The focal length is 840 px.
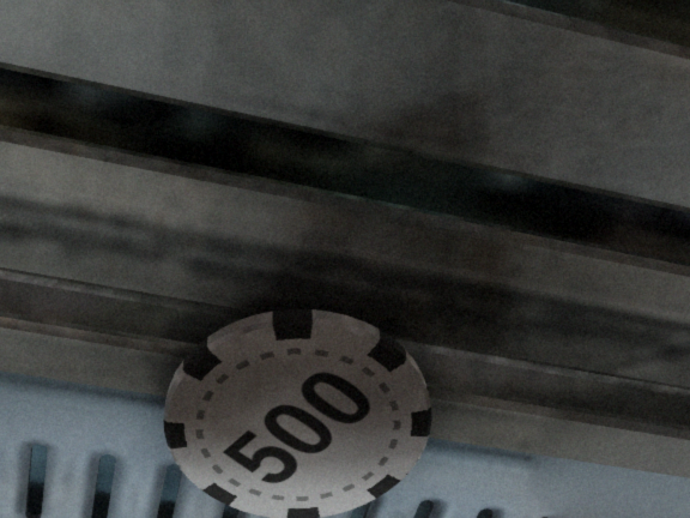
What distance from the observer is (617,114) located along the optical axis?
0.11m

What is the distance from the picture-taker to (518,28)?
4.04 inches

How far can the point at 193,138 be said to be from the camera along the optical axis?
0.372ft

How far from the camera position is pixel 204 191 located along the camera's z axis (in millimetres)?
111

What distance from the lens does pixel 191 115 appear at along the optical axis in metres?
0.11

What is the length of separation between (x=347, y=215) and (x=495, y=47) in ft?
0.10

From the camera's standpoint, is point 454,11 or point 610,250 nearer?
point 454,11

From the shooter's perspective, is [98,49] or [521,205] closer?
[98,49]

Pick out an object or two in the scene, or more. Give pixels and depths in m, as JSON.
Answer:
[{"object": "poker chip", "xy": [260, 437], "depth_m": 0.123}]

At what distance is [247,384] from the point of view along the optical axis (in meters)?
0.12

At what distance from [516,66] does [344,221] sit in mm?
30

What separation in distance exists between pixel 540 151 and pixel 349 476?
57mm

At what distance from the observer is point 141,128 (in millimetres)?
112

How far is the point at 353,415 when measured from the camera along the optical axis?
12.2cm

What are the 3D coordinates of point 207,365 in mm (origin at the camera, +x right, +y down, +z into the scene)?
(-19, 15, 116)

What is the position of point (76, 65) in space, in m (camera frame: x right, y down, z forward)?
(-0.033, -0.024, 0.101)

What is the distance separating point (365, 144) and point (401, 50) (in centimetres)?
1.3
